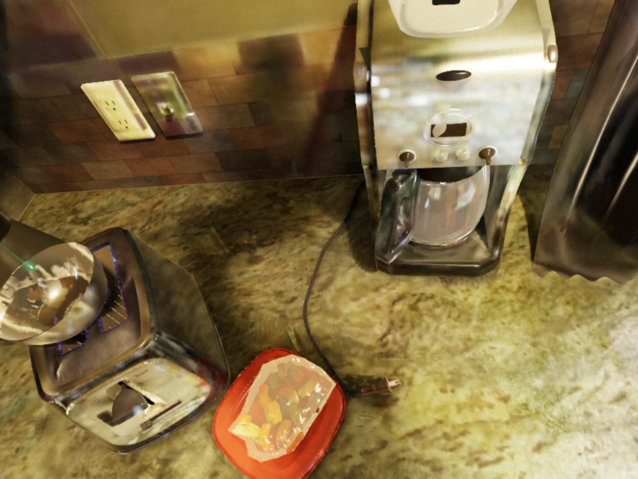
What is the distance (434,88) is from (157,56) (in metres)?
0.458

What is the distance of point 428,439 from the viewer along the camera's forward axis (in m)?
0.491

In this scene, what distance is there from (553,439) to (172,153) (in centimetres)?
76.7

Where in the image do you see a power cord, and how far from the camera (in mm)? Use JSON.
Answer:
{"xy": [386, 384], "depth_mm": 516}

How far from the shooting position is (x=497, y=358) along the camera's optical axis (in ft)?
1.751

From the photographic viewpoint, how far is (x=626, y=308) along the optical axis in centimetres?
54.1

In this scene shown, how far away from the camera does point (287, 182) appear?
810mm

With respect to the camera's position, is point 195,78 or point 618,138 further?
point 195,78

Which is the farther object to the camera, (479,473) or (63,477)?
(63,477)

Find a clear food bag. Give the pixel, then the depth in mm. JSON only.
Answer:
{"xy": [286, 400], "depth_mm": 523}

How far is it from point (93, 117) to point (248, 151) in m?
0.286

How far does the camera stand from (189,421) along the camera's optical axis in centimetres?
54.6

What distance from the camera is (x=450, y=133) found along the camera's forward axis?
0.412 m

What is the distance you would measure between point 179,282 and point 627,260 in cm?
65.5

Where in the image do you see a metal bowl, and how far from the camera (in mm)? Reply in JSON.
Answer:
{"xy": [45, 275], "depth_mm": 483}

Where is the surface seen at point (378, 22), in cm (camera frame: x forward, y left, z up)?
(41.0, -6.1, 22.4)

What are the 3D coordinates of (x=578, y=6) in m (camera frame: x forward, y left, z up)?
(0.508, -0.334, 0.300)

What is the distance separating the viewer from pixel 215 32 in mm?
588

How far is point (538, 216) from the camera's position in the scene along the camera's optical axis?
654 millimetres

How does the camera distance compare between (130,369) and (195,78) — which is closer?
(130,369)
